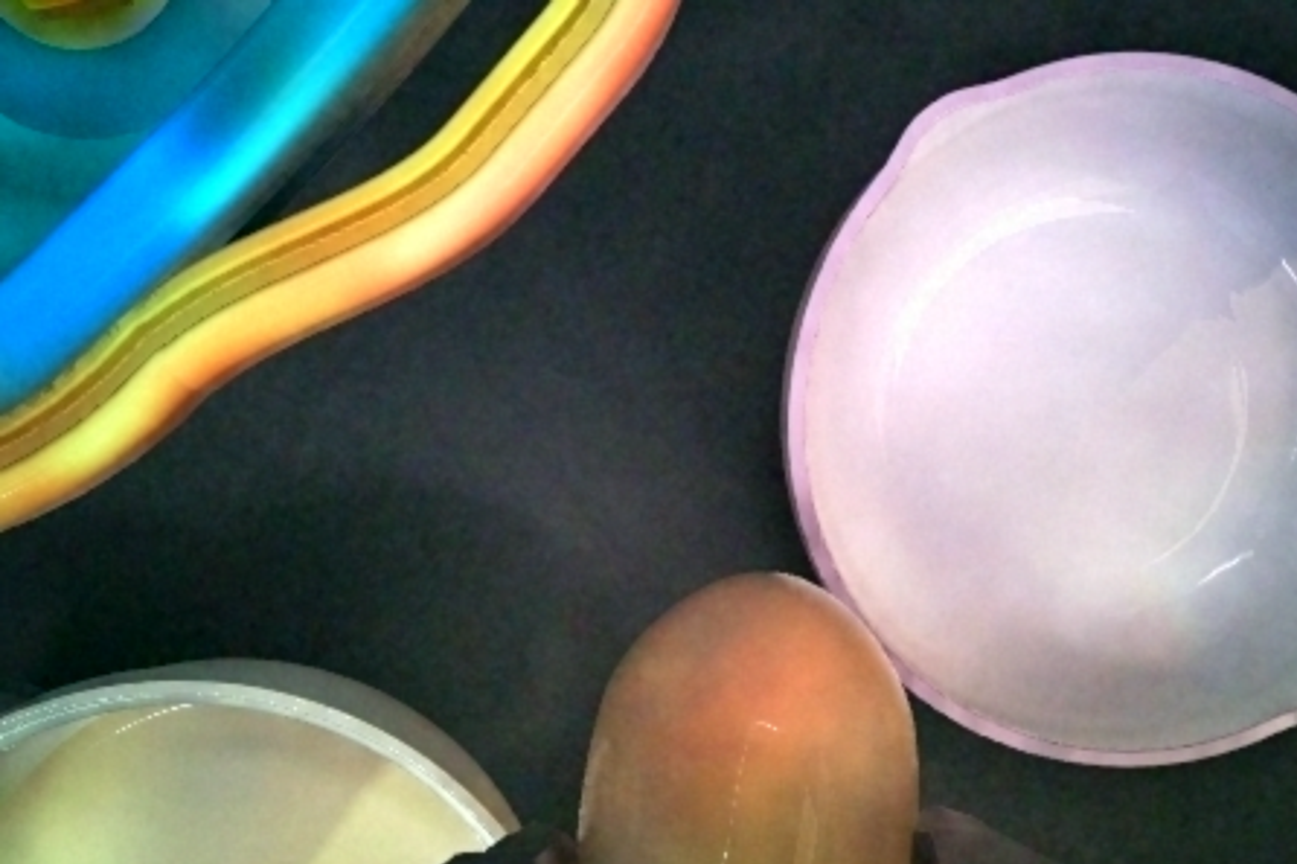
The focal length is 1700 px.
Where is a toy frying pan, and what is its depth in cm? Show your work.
Position in the image: (1185, 539)
Edges: (1134, 52), (1134, 765)
Span in the image = 765 - 52 = 713 px
Physical span ≈ 11.7 cm
Distance = focal length × physical span / span in the image = 1700 × 11.7 / 713 = 27.9 cm
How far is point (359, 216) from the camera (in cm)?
17.3
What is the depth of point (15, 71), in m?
0.281
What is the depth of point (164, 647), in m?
0.295
